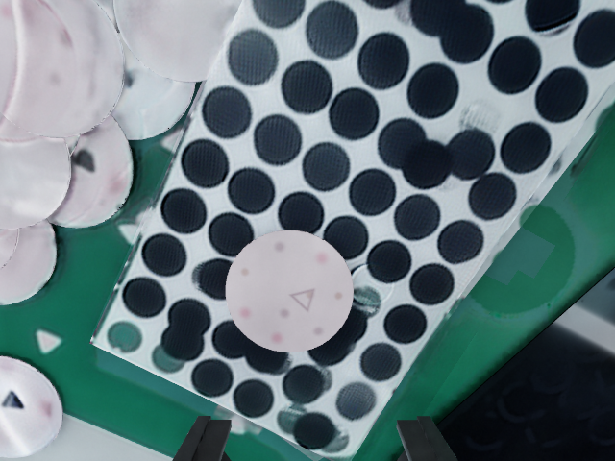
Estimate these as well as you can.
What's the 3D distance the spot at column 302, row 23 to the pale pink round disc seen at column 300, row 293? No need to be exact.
approx. 9 cm
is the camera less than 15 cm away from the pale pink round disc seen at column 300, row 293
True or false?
true
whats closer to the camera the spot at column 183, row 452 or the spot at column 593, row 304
the spot at column 183, row 452
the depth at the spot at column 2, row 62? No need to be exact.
approx. 9 cm
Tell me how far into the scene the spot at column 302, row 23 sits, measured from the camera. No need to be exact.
approx. 9 cm
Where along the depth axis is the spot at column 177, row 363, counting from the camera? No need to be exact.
approx. 12 cm
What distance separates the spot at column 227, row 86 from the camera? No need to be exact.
approx. 10 cm
